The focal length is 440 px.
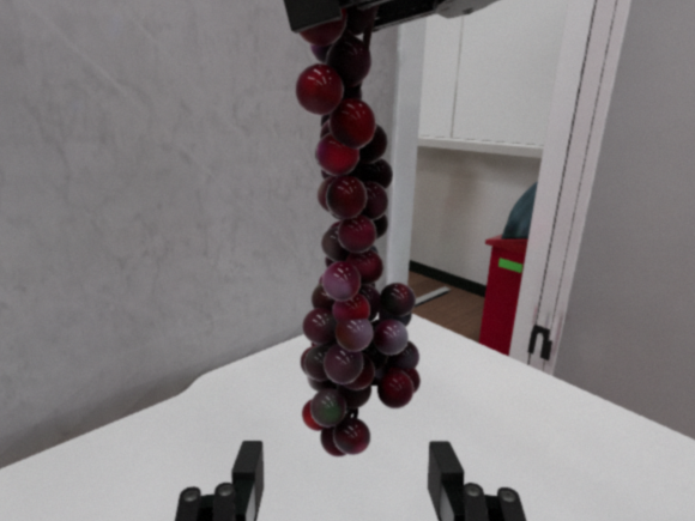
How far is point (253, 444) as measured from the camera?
158 mm

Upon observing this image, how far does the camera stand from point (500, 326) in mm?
1724

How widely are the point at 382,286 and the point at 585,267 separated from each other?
2.607ft

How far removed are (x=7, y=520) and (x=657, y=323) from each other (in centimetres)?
144.8

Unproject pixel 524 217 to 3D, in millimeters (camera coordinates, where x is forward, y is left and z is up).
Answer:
(1581, -616, 152)

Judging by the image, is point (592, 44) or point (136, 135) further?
point (592, 44)

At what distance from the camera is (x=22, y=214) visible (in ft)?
1.493

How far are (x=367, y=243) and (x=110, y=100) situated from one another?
429 millimetres

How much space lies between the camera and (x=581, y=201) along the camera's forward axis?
4.322 ft

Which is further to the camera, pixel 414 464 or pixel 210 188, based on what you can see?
pixel 210 188

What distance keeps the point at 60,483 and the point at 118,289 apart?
21.8cm

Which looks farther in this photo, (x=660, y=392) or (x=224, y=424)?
(x=660, y=392)

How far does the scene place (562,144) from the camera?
1321mm

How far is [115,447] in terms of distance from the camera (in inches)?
20.09

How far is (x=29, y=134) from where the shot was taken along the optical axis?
0.441 m

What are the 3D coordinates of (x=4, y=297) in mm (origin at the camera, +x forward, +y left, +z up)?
(463, 370, -40)

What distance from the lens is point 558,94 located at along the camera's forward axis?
1298 mm

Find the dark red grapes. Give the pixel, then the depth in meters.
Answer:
[331,367], 0.209 meters
